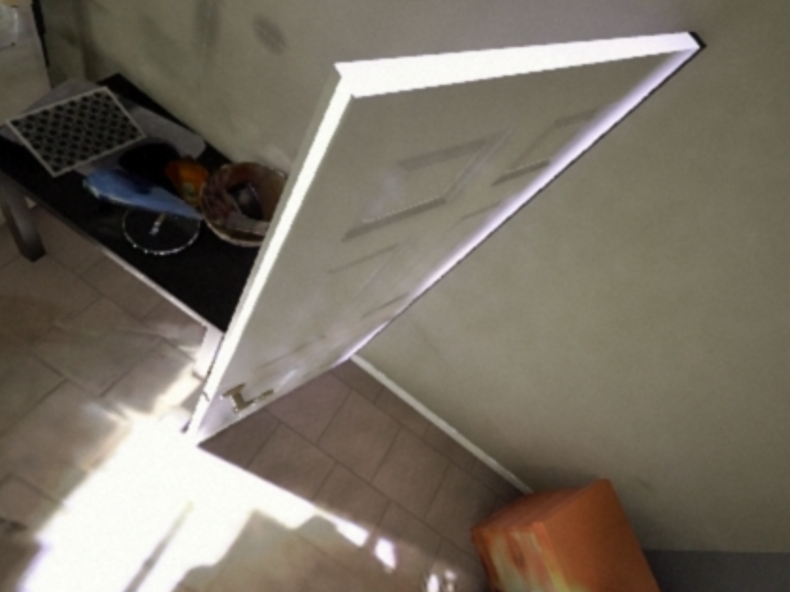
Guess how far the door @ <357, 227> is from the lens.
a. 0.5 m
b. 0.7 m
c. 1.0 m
b. 0.7 m
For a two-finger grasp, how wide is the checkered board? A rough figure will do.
0.2 m
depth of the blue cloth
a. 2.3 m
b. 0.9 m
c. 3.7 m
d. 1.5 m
d. 1.5 m
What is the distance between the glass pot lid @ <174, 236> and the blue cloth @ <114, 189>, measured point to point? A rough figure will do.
0.2 m
